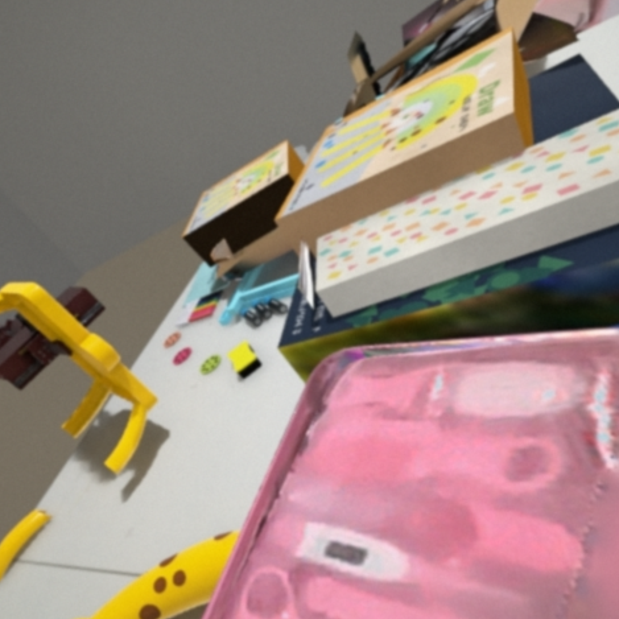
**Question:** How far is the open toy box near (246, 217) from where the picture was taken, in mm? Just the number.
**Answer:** 715

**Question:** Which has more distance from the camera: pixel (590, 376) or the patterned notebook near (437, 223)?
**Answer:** patterned notebook near (437, 223)

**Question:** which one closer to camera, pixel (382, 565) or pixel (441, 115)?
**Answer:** pixel (382, 565)

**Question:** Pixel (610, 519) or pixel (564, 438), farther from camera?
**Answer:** pixel (564, 438)

